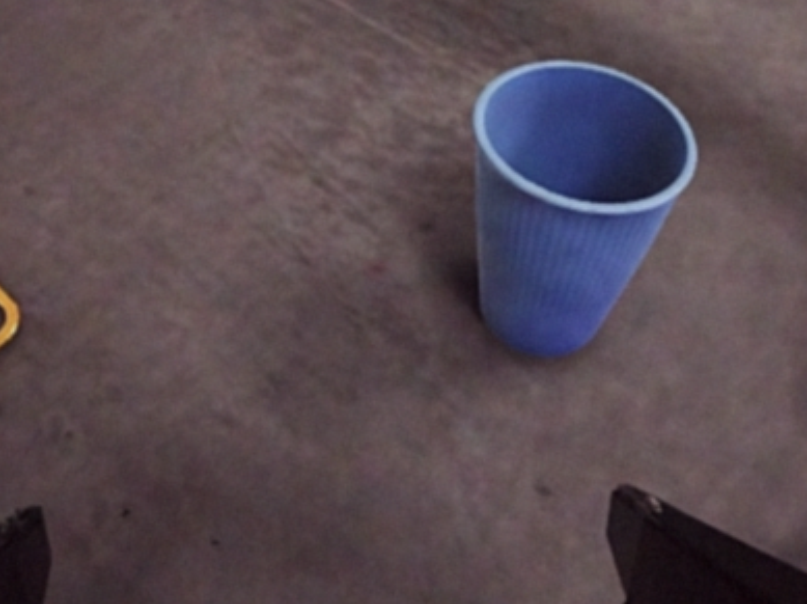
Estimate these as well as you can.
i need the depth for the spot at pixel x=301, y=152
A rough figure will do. 17 inches
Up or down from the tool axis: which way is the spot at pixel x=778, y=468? down
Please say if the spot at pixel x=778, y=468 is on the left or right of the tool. right
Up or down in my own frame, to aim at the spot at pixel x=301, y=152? up
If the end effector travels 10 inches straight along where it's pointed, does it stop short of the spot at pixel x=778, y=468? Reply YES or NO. NO
